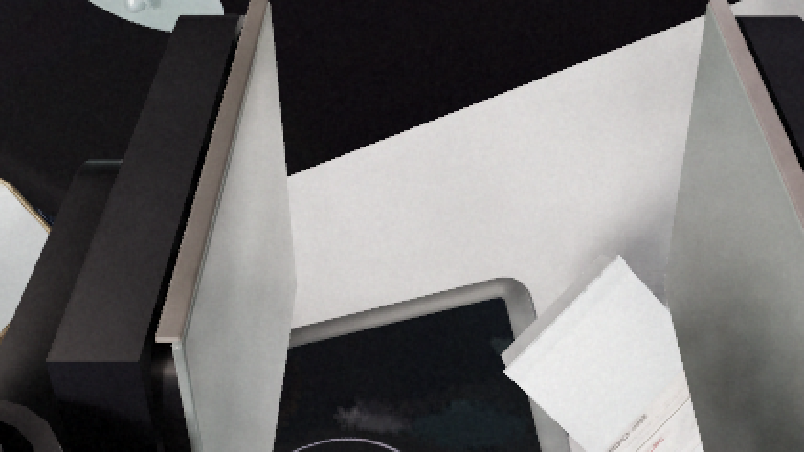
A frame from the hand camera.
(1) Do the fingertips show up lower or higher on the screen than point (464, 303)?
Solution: In the photo, the fingertips appear higher than point (464, 303).
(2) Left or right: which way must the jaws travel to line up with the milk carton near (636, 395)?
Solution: My answer: right.
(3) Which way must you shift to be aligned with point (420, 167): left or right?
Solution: Left, no doubt.
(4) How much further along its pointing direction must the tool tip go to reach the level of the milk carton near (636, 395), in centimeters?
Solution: It's 10.1cm.
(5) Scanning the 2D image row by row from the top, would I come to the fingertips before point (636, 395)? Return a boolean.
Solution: True.
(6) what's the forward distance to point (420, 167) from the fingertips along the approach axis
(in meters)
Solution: Approx. 0.244m.
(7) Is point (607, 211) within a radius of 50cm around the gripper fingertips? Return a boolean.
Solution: true
